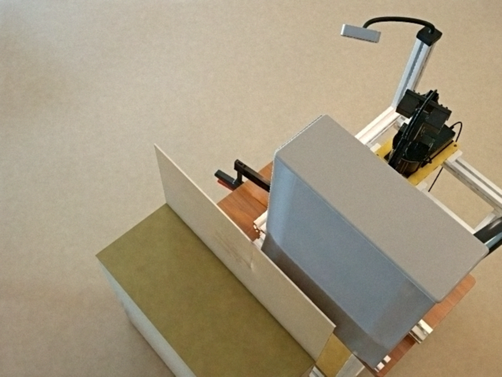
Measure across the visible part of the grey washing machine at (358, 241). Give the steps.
Actual span ≈ 38.3 cm
Endpoints: (273, 160), (430, 309)
Span in pixels = sqrt((430 - 273)^2 + (309 - 160)^2) = 216 px
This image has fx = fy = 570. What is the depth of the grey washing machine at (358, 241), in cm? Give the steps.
Distance = focal length * actual span / span in pixels = 570 * 38.3 / 216 = 101.1 cm
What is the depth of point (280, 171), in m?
1.080
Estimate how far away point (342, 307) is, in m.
1.222
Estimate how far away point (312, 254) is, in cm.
117.6
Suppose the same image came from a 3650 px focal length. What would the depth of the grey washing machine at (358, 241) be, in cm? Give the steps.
Distance = focal length * actual span / span in pixels = 3650 * 38.3 / 216 = 647.2 cm
